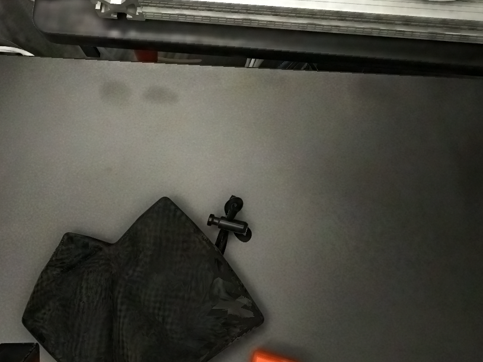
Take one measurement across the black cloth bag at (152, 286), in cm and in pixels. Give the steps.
Real size ≈ 14.7 cm
Edge pixels: (56, 361), (239, 220)
Size in pixels = √((239 − 56)² + (361 − 220)²) = 231 px
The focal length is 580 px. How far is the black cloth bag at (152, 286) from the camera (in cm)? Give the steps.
Depth = focal length × real size / size in pixels = 580 × 14.7 / 231 = 36.9 cm
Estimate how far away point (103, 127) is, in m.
0.412
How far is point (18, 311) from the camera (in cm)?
38.6
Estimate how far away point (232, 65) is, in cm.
132.5
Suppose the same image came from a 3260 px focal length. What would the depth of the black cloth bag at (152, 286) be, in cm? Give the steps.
Depth = focal length × real size / size in pixels = 3260 × 14.7 / 231 = 207.5 cm
